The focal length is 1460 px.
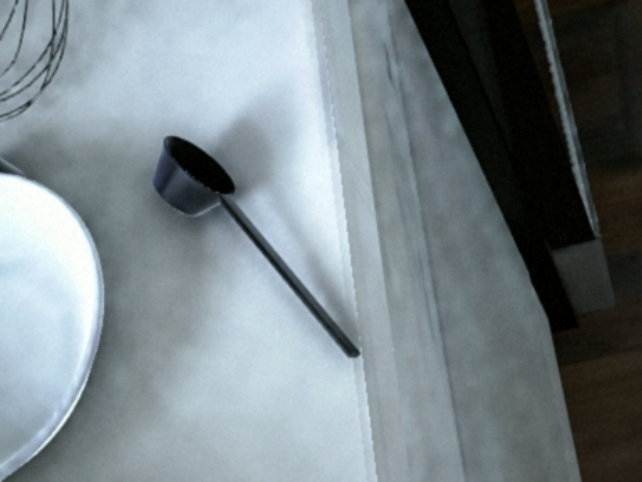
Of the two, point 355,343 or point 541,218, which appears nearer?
point 355,343

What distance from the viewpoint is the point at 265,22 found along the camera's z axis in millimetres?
619

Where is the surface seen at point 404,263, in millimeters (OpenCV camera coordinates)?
(38, 10, 679)

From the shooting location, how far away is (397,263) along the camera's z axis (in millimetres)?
661

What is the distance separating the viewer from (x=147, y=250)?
1.929 ft

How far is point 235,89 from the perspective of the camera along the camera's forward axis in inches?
23.97

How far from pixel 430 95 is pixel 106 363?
15.91 inches

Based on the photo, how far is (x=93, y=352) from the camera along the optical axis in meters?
0.53

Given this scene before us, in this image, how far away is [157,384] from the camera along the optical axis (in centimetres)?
56.1

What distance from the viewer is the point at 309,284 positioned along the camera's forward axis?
55.9cm

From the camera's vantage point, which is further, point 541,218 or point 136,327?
point 541,218

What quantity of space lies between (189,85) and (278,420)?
158mm

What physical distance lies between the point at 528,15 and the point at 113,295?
0.63m

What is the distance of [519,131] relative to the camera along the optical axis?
1133 millimetres

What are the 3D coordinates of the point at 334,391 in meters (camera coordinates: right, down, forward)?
(0.005, 0.055, 0.537)

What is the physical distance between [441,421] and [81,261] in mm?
200

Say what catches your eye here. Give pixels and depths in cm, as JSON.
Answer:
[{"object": "black measuring scoop", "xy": [187, 177], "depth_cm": 56.0}]
